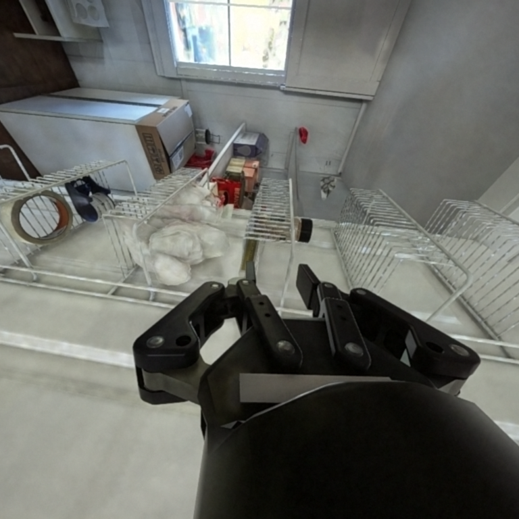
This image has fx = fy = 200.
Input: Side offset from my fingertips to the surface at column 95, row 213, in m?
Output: Left: 0.342 m
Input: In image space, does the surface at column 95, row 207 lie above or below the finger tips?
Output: Above
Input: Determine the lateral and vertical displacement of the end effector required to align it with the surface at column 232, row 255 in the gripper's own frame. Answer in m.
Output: Left: 0.051 m / down: 0.073 m
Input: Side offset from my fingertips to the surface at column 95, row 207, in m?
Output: Left: 0.340 m
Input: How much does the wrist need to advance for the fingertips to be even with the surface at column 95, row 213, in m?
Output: Around 0.287 m
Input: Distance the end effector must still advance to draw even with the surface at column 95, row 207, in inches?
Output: Around 11.5 in
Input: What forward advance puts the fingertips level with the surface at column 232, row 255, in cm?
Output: Around 23.1 cm
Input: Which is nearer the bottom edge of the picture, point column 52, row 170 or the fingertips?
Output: The fingertips
